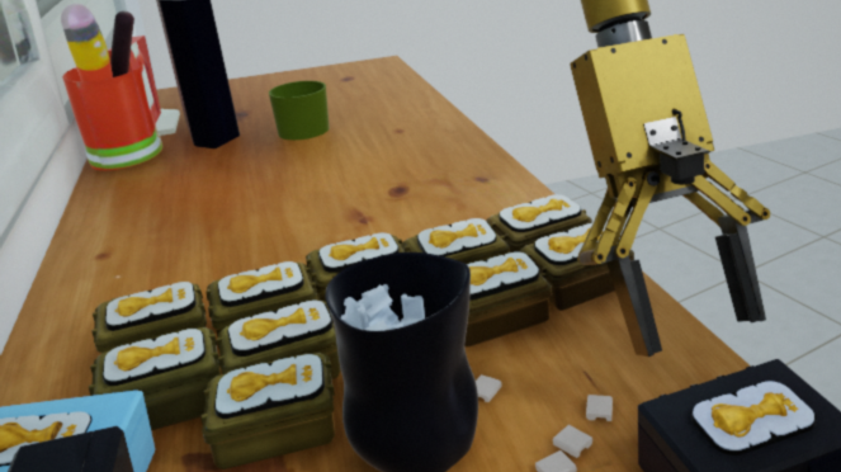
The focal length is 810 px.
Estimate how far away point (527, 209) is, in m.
0.845
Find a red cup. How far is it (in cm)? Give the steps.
Location: (118, 105)
Edges: (104, 79), (126, 167)
Size in pixels = sqrt((126 - 104)^2 + (167 - 79)^2) = 91 px
Physical size ≈ 13.2 cm
Depth = focal length * physical size / size in pixels = 810 * 13.2 / 91 = 117.5 cm
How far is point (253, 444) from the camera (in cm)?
59.7
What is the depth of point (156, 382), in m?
0.639
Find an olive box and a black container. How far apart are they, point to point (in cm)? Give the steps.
Olive box: at (275, 405), depth ≈ 59.6 cm
Black container: at (414, 383), depth ≈ 54.2 cm
Offset in the image plane ≈ 11.1 cm
Depth offset = 59.6 - 54.2 = 5.4 cm
Total distance = sqrt(offset in the image plane^2 + depth offset^2) = sqrt(11.1^2 + 5.4^2) = 12.3 cm
